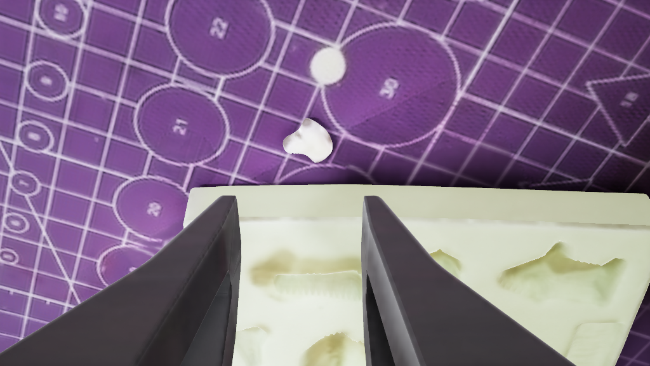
What's the depth of the spot at (42, 244) in this frame, in cm? Return JSON.
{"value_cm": 17.7}

Could you figure out which of the spot at (377, 97) and the spot at (287, 347) is farther away? Return JSON.
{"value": "spot at (287, 347)"}

In this image, which is closer: the spot at (595, 313) or the spot at (172, 362)? Return JSON.
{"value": "spot at (172, 362)"}

